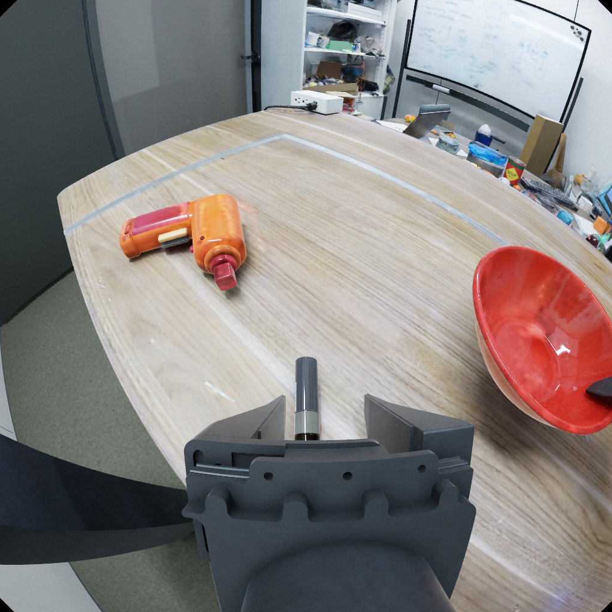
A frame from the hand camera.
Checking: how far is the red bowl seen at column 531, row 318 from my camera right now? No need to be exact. It's about 8 inches away.
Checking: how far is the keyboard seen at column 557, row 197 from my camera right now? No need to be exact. It's about 30 inches away.
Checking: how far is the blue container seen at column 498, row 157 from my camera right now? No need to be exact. It's about 28 inches away.
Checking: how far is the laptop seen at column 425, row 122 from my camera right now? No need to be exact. It's about 29 inches away.
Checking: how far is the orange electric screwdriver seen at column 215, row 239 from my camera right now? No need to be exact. It's about 10 inches away.
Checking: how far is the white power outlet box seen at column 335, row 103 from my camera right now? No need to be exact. It's about 25 inches away.
